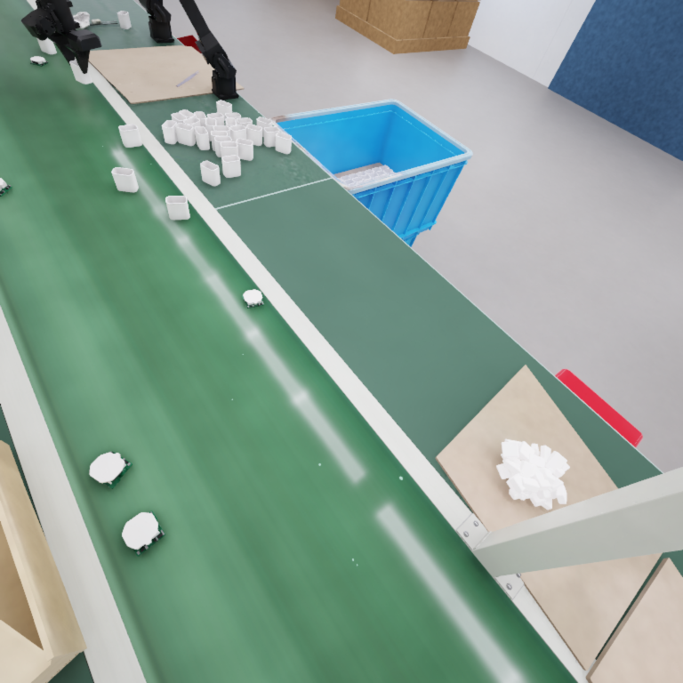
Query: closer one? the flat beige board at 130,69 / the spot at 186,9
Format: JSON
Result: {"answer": "spot at 186,9"}
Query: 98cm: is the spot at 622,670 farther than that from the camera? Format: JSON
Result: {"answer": false}
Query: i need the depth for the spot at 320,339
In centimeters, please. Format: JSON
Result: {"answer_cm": 69.8}
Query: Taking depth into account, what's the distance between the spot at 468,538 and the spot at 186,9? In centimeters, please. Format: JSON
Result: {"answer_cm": 138.9}
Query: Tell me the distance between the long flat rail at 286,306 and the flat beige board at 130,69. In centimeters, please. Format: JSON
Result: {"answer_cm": 108.2}
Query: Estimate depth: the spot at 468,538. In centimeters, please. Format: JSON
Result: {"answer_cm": 53.3}
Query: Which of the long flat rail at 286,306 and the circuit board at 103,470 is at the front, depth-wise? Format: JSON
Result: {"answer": "circuit board"}
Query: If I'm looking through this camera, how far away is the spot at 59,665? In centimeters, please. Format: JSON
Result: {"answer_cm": 37.4}
